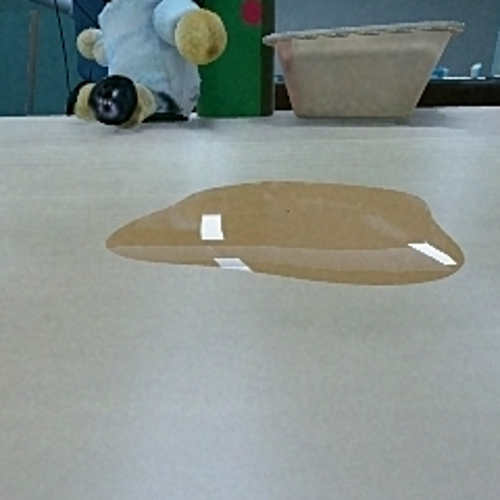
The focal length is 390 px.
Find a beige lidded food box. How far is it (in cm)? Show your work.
Pixel: (323, 71)
Endpoints: (363, 33), (368, 118)
Apparent size = sqrt((368 - 363)^2 + (118 - 33)^2) = 85 px
Physical size ≈ 5.4 cm
Distance = focal length * physical size / apparent size = 390 * 5.4 / 85 = 24.8 cm
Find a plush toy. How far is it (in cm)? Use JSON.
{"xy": [173, 23], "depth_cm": 23.3}
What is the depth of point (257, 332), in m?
0.037
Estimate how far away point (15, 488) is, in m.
0.023
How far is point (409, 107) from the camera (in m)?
0.259
